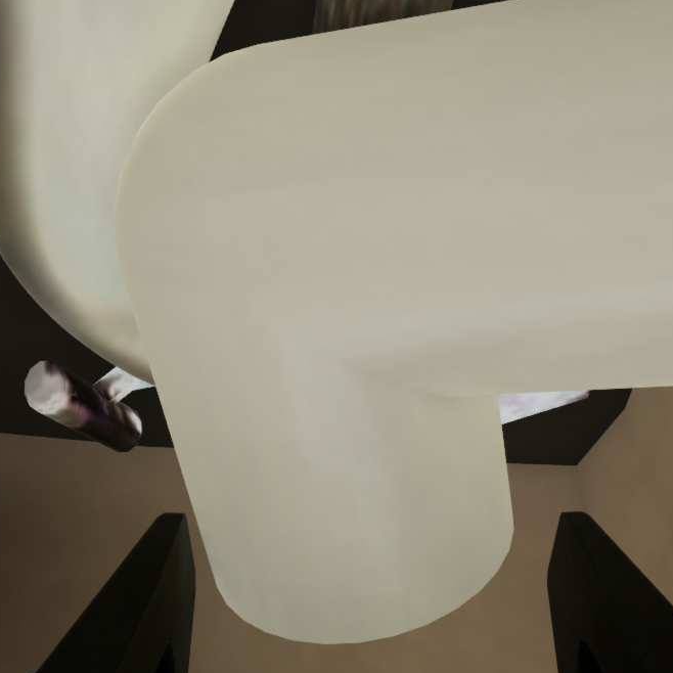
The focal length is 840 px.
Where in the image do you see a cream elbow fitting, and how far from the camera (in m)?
(320, 293), 0.073 m

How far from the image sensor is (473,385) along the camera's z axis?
0.079 meters

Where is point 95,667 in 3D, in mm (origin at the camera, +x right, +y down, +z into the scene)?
(-22, 30, 76)

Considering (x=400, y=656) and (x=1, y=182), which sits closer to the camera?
(x=1, y=182)

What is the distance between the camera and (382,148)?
69 mm

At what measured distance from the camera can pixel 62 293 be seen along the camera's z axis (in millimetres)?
118

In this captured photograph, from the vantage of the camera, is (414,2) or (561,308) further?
(414,2)

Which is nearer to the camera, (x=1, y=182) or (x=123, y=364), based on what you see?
(x=1, y=182)

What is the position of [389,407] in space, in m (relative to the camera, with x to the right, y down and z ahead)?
(0.005, 0.007, 0.080)

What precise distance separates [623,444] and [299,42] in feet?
0.417

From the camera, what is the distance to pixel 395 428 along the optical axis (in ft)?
0.267

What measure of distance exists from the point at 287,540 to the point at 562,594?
1.56 inches

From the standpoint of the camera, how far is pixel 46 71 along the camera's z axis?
9.2 cm

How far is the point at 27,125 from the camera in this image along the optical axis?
0.098 meters

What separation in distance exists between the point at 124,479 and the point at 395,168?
0.130m

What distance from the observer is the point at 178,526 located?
10.1 centimetres

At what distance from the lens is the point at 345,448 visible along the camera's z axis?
3.19 inches

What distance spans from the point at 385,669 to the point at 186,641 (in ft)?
0.203
